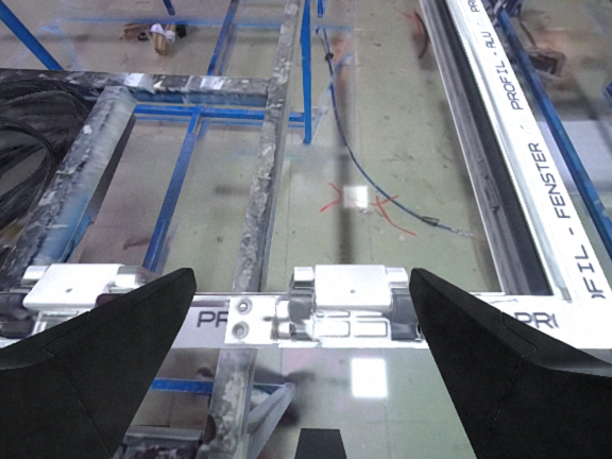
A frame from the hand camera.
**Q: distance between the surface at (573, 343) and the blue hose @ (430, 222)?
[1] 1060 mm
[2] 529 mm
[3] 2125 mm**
[1]

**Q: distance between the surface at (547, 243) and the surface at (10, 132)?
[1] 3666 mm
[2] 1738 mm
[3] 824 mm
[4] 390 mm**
[3]

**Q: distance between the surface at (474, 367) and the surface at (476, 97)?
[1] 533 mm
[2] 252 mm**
[1]

